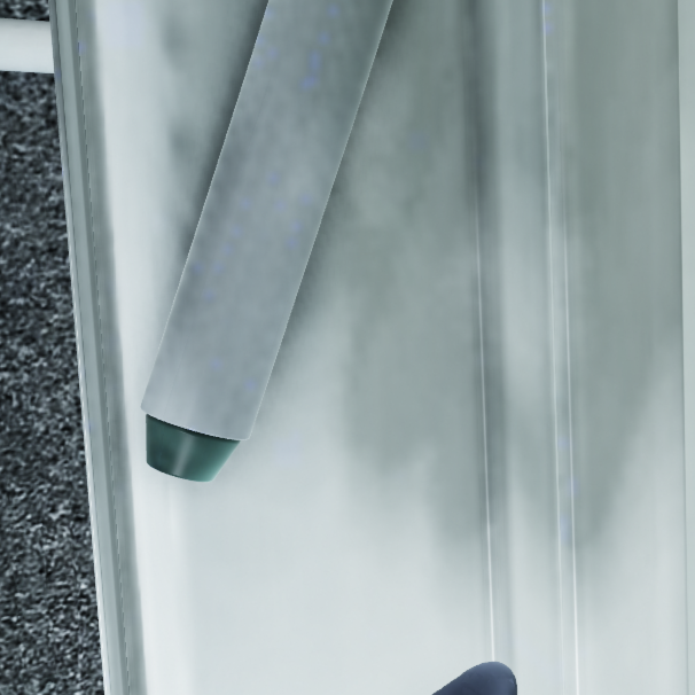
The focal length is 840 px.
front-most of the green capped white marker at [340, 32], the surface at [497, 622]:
the green capped white marker at [340, 32]
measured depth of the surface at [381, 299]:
6.0 inches
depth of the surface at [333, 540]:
6.1 inches
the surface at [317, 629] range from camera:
6.1 inches
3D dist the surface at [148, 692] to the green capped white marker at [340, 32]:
4.5 inches
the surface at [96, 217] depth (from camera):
5.4 inches
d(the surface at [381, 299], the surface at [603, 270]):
1.6 inches
